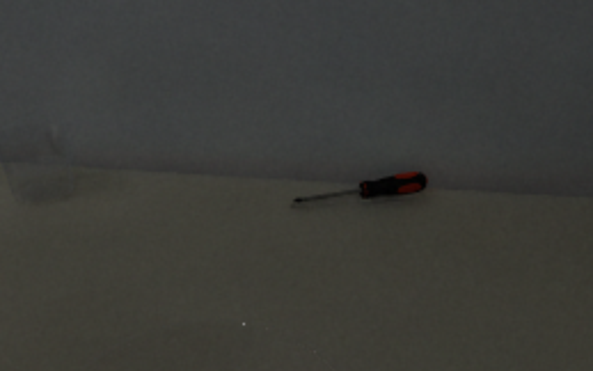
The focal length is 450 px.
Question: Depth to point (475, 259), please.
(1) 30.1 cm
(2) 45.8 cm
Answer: (2) 45.8 cm

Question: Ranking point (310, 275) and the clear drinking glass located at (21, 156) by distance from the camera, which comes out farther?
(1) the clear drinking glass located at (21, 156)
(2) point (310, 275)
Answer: (1) the clear drinking glass located at (21, 156)

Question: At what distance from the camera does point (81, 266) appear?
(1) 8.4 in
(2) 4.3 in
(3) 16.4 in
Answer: (3) 16.4 in

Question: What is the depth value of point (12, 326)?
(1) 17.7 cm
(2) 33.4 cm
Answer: (2) 33.4 cm

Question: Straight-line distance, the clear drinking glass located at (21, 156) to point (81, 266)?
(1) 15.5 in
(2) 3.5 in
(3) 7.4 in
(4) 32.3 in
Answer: (3) 7.4 in

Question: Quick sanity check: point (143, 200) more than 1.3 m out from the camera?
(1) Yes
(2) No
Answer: (2) No

